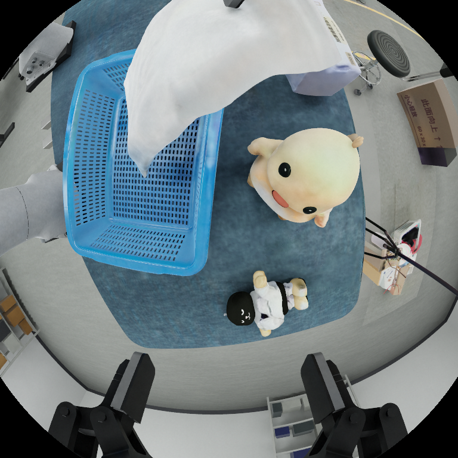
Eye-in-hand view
In the gripper's forward direction, the gap from the tips to the white pouch at (163, 83) measures 0.062 m.
The yellow plush toy at (306, 182) is located 0.155 m from the end effector's fingertips.
The left/right gap between the gripper fingers and the white pouch at (163, 83) measures 0.045 m left.
